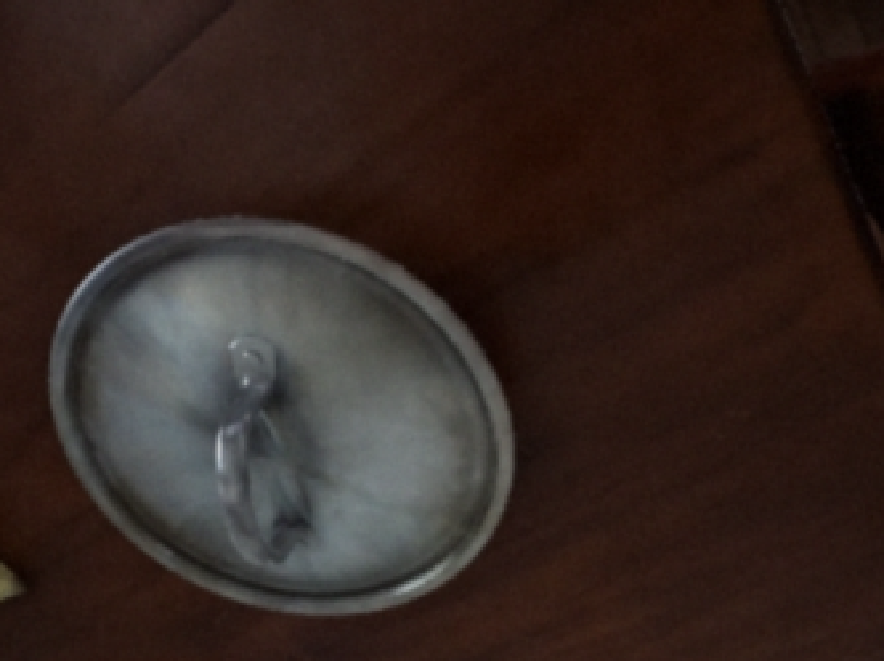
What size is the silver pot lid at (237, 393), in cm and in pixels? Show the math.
Actual size ≈ 18.9 cm
Edge pixels: (66, 308), (496, 522)
Apparent size = √((496 - 66)² + (522 - 308)²) = 480 px
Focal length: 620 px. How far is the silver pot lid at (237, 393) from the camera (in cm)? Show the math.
Distance = focal length · actual size / apparent size = 620 · 18.9 / 480 = 24.4 cm
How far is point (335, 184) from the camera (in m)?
0.24
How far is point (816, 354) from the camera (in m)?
0.27
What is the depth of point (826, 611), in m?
0.33
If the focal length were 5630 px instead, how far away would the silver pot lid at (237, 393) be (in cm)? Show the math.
Distance = focal length · actual size / apparent size = 5630 · 18.9 / 480 = 221.7 cm
